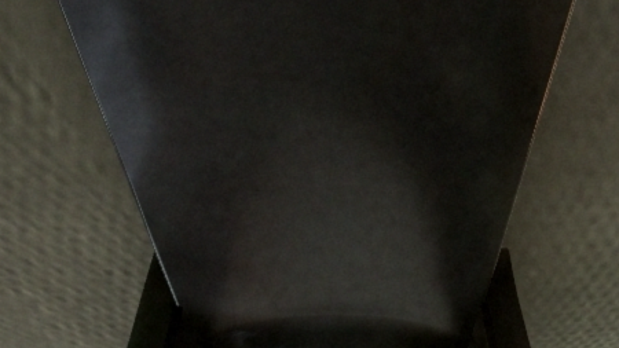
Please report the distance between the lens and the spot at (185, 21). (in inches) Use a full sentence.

The range from the camera to the spot at (185, 21) is 2.5 inches.

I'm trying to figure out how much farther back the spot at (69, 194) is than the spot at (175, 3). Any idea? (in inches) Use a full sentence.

The spot at (69, 194) is more remote from the camera than the spot at (175, 3) by 2.0 inches.

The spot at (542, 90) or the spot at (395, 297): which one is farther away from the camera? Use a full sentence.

In this photo, of the spot at (542, 90) and the spot at (395, 297), the more distant one is the spot at (395, 297).

